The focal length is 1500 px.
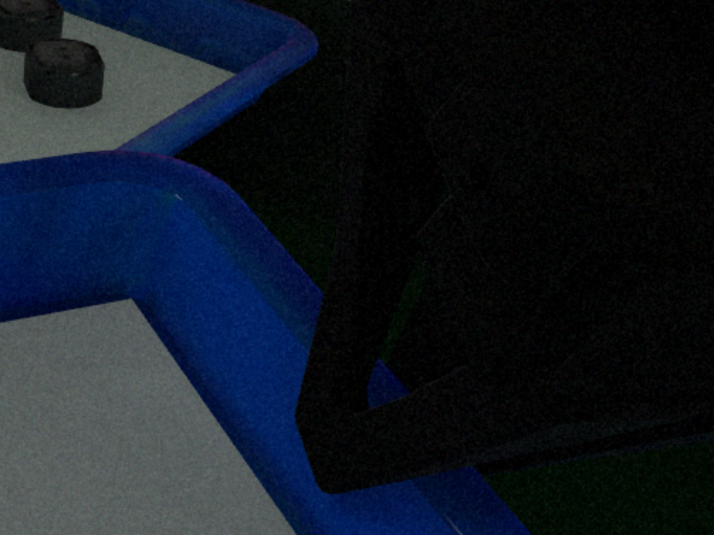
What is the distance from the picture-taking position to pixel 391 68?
0.599 ft

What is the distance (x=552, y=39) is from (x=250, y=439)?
4.96 inches

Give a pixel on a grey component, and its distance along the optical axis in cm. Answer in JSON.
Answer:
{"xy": [68, 70], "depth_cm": 47.8}

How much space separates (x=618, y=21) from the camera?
14.2cm

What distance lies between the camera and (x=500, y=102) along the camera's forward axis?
0.131m

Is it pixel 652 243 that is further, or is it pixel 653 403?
pixel 653 403

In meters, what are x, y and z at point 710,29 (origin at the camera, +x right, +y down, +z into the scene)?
(0.033, -0.022, 0.145)

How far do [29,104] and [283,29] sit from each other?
93 mm

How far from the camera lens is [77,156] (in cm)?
27.3

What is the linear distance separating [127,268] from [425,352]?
7.2cm

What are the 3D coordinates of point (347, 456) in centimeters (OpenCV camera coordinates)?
(-0.1, 2.7, 21.5)

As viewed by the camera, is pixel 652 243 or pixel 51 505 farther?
pixel 51 505

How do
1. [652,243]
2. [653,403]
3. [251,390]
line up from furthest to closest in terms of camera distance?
[251,390] > [653,403] > [652,243]

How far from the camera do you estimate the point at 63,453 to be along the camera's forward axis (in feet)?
0.771

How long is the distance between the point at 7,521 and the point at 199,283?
0.060 m

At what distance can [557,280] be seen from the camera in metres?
0.131

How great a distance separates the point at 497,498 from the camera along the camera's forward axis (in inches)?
8.28

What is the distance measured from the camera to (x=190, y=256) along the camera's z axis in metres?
0.265
